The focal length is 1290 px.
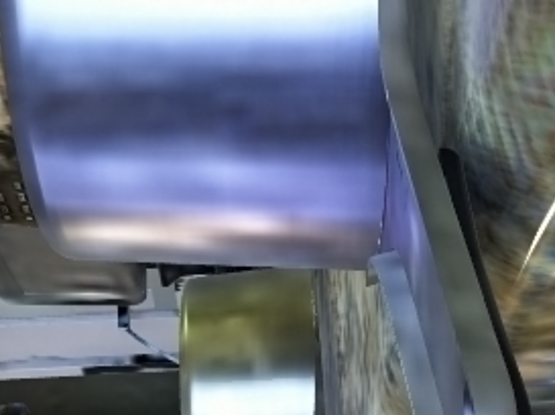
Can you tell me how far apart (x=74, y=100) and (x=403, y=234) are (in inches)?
1.64

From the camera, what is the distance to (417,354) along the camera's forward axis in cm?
13.5

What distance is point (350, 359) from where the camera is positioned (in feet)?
0.85

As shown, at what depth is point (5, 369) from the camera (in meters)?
2.02

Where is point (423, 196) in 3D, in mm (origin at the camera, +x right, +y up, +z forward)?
(14, 1, 120)

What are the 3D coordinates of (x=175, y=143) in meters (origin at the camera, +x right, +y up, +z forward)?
(-0.012, 0.008, 0.156)

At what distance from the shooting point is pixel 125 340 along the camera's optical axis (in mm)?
1981

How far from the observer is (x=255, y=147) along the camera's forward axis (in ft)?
0.51

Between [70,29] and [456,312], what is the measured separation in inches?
2.55

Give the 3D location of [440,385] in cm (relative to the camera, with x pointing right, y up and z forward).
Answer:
(1.6, -1.8, 12.8)

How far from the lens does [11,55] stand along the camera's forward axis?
0.497ft

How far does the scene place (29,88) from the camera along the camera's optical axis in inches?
6.01

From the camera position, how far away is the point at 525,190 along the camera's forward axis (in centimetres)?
12.7

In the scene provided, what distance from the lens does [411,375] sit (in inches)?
5.24
